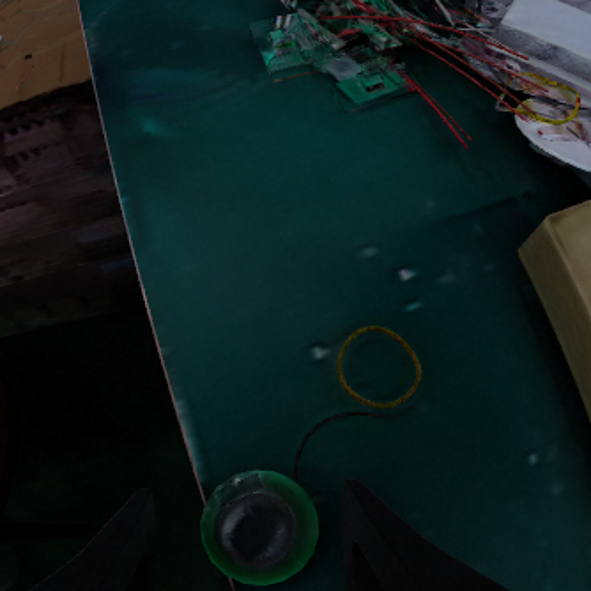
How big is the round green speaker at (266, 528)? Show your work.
Physical span: about 2.9 cm
Opposite edges: (199, 528), (318, 528)
Span in the image = 318 - 199 = 119 px
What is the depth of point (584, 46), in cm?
11.5
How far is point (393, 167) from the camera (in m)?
0.141
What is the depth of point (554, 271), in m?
0.099
